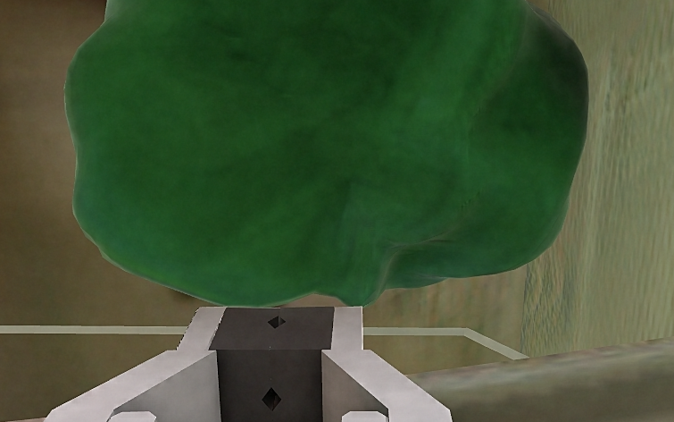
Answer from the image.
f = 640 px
Q: What's nearer the camera in this picture, point <345, 410> or point <345, 78>?
A: point <345, 410>
Q: I need to know which is nearer the camera, point <496, 61> or point <250, 310>.
A: point <250, 310>
Q: Checking: how far is point <285, 97> from my camera right now? (Unit: millimeters)
A: 249
Q: Measure how far point <345, 410> and point <345, 78> are from each other. (Unit: millimeters)
A: 172
Q: Depth comparison between point <42, 405> and point <492, 63>: which is farther?
A: point <42, 405>
